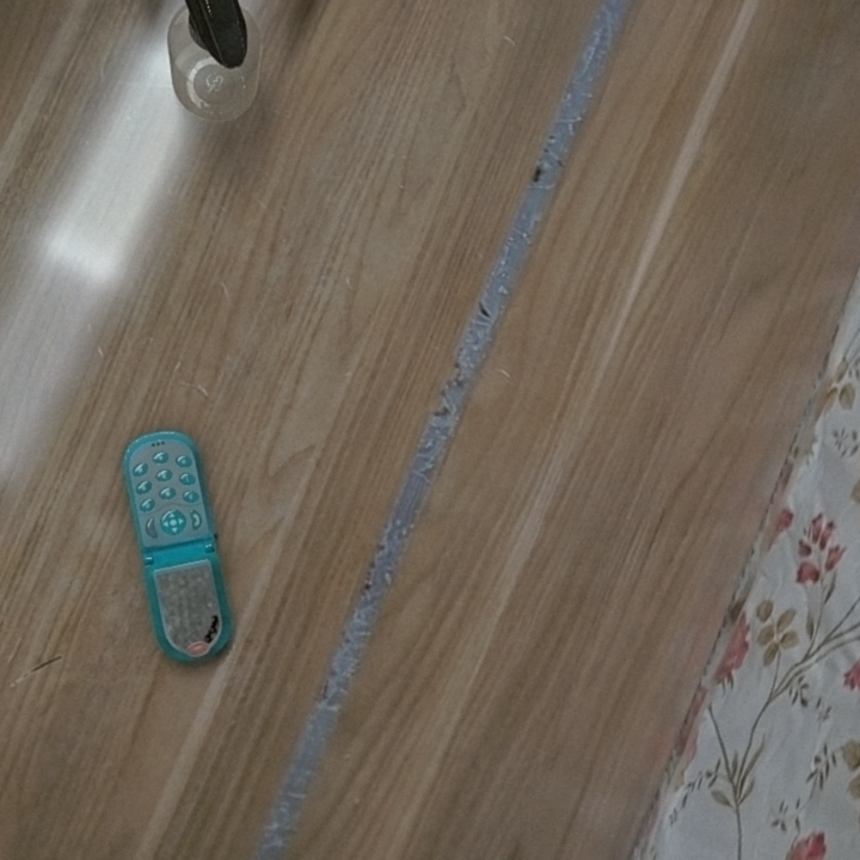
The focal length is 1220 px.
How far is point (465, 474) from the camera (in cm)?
92.1
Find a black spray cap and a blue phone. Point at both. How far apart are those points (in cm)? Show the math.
Black spray cap: at (212, 17), depth ≈ 71.0 cm
Blue phone: at (183, 553), depth ≈ 84.9 cm
Difference across the image ≈ 32.9 cm
Depth difference = 84.9 − 71.0 = 13.9 cm
Total distance = √(difference across the image² + depth difference²) = √(32.9² + 13.9²) = 35.7 cm
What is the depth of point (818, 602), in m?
0.884
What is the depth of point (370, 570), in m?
0.903
